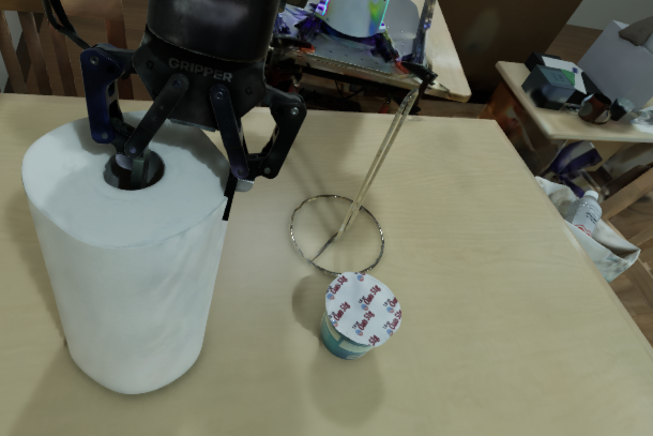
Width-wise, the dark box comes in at 7.3in.
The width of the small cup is 4.4in.
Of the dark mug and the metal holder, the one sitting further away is the dark mug.
